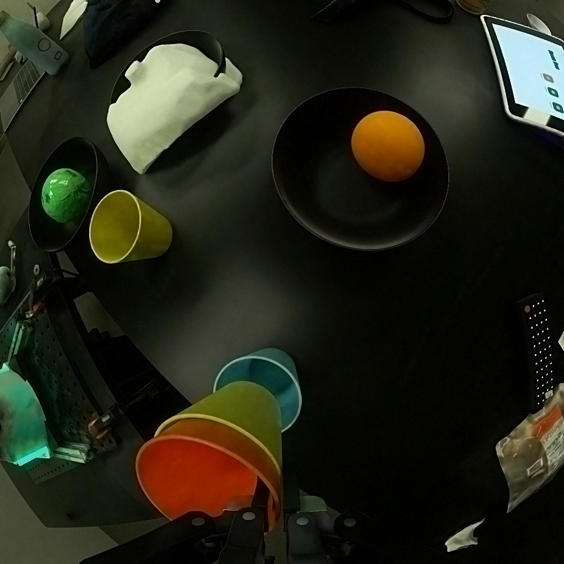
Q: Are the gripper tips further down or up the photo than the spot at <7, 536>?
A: up
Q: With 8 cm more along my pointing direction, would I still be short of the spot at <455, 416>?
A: yes
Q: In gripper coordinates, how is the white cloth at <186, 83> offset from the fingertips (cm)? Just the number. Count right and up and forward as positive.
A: (-9.6, +31.0, +10.0)
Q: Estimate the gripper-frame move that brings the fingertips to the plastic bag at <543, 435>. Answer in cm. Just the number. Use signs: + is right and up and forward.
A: (+37.3, -11.2, +9.4)
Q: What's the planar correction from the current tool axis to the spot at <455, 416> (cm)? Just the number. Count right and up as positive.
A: (+22.2, -6.6)
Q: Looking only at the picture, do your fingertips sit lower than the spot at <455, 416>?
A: yes
